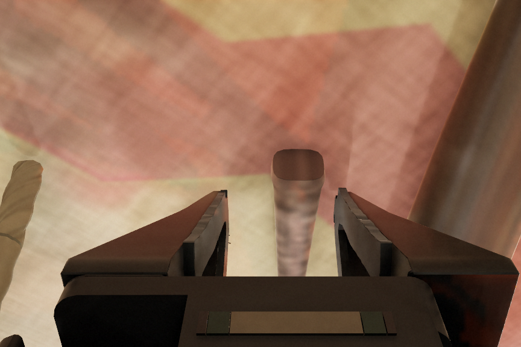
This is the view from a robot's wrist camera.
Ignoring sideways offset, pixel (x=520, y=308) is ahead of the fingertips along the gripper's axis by 1.9 centimeters.
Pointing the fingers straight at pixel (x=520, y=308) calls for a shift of 10.3 centimeters to the right and 6.6 centimeters down.
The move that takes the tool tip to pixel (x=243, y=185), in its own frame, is 1.3 centimeters to the left, 0.4 centimeters up and 0.7 centimeters forward.
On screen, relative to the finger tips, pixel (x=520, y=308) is lower.
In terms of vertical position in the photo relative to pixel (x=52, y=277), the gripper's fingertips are further up.
